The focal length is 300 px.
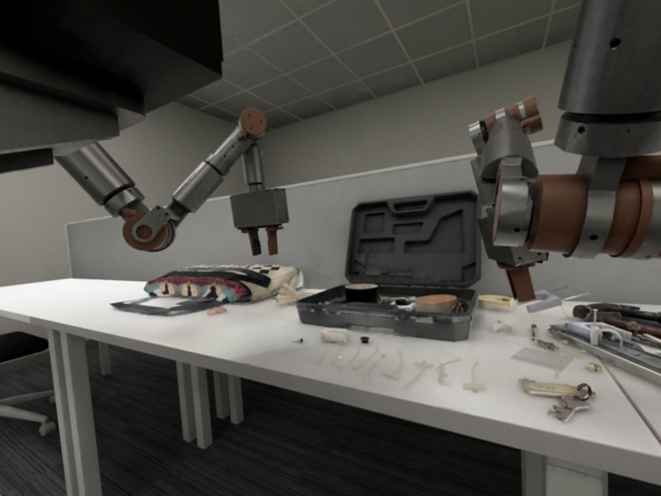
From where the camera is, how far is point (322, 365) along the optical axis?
0.451m

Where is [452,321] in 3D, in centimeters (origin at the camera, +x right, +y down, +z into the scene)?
(20.2, 12.2, 50.0)

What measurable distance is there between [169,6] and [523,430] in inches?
17.01

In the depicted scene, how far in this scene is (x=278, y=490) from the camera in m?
1.117

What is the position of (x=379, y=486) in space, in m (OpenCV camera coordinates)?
(0.181, 0.896, 1.112)

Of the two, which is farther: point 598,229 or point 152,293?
point 152,293

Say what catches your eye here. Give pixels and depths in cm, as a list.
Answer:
- tape roll (427,303): 66.1 cm
- black tool case lid (397,254): 87.6 cm

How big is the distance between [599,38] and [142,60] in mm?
278

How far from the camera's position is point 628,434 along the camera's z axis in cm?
27.0

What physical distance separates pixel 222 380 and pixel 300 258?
36.86 inches

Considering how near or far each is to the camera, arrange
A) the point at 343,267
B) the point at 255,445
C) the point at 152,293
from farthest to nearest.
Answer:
1. the point at 255,445
2. the point at 152,293
3. the point at 343,267

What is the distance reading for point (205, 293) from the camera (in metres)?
1.005

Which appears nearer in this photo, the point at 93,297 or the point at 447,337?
the point at 447,337

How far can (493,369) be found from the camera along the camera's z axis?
407 millimetres

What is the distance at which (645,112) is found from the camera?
198 mm

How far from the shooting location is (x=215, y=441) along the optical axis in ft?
4.637

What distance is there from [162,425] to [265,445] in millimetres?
628

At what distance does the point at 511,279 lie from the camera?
1.779ft
